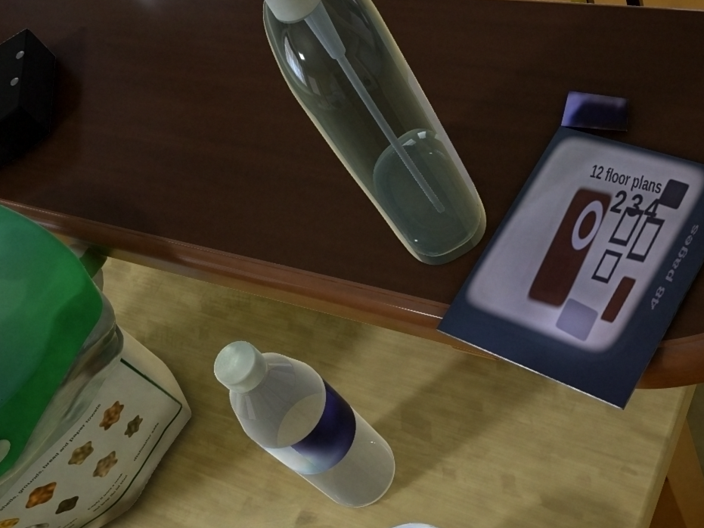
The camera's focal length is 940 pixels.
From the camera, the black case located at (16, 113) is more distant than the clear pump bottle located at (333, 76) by 34.9 cm.
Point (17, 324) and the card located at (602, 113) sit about 42.7 cm from each other.
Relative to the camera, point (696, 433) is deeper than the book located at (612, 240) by 60.3 cm.
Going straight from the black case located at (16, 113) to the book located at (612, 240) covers 52.8 cm.
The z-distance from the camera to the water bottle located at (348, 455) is 66.8 cm.
